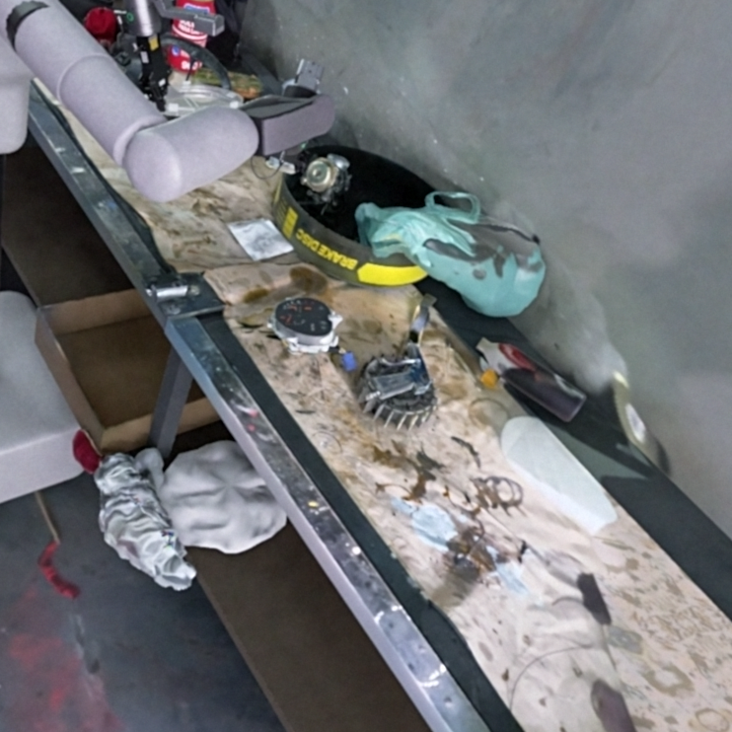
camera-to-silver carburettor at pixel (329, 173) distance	157 cm
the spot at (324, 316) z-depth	133 cm
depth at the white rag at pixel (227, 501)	156 cm
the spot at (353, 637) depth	152 cm
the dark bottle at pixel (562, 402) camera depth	145 cm
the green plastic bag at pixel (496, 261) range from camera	149 cm
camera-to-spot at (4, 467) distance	166 cm
